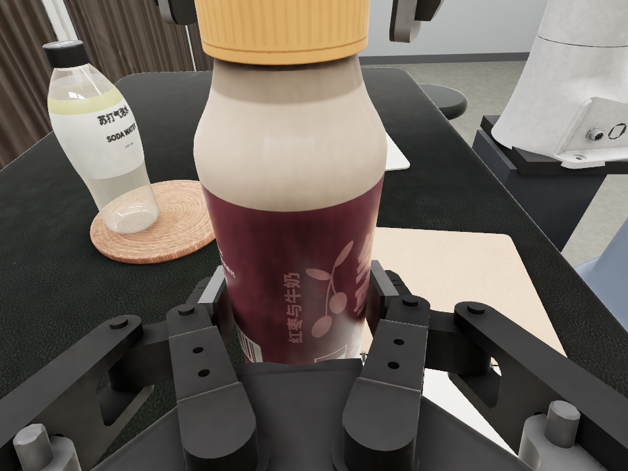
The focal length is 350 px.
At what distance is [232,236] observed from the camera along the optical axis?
97 millimetres

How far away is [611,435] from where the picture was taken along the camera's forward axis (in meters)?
0.064

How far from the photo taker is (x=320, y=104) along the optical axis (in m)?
0.078

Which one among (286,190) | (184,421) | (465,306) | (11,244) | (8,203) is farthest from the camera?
(8,203)

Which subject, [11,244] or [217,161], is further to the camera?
[11,244]

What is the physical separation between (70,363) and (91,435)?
0.059 feet

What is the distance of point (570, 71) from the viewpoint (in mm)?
454

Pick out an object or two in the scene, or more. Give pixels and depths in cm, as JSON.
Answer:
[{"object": "clear bottle", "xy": [90, 132], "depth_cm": 30.2}]

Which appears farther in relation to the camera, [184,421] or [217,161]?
[217,161]

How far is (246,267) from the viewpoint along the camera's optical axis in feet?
0.337

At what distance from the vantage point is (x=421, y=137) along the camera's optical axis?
59.7 cm

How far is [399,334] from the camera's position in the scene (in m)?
0.087

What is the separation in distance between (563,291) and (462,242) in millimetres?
97

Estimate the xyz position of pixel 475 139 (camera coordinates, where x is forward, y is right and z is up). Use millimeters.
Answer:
(632, 284, 168)

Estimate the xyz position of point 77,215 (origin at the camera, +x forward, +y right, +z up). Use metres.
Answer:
(0.431, -0.292, 0.024)

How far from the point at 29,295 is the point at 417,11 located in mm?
396

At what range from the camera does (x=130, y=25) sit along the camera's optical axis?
111.1 centimetres

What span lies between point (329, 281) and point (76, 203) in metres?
0.469
